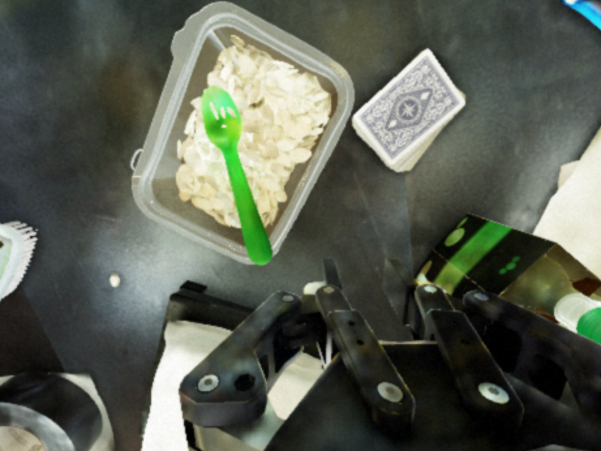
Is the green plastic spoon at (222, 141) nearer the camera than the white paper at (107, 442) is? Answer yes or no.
yes
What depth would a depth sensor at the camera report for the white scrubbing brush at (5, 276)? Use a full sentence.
In this image, the depth of the white scrubbing brush at (5, 276) is roughly 31.3 centimetres.
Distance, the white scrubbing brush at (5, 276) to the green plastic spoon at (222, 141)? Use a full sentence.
A straight line from the white scrubbing brush at (5, 276) to the green plastic spoon at (222, 141) would be 30.4 centimetres long.
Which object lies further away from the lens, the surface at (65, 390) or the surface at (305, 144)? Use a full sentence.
Of the surface at (65, 390) and the surface at (305, 144), the more remote from the camera is the surface at (65, 390).
